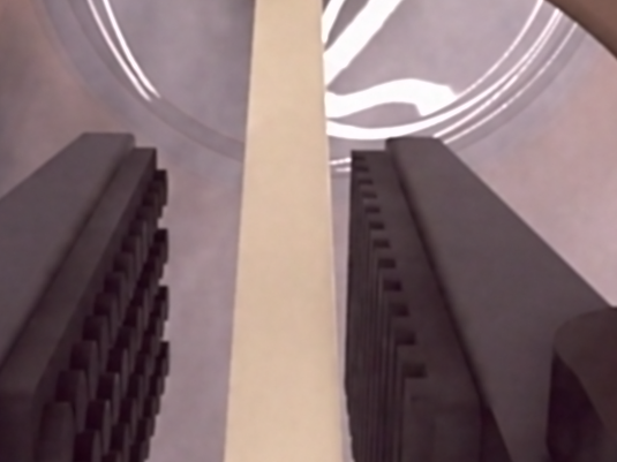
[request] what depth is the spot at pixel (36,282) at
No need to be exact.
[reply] Close to 7 cm.
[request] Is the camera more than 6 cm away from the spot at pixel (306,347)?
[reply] yep
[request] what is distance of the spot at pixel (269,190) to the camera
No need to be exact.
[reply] 12 cm.
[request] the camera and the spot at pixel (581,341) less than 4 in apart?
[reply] yep
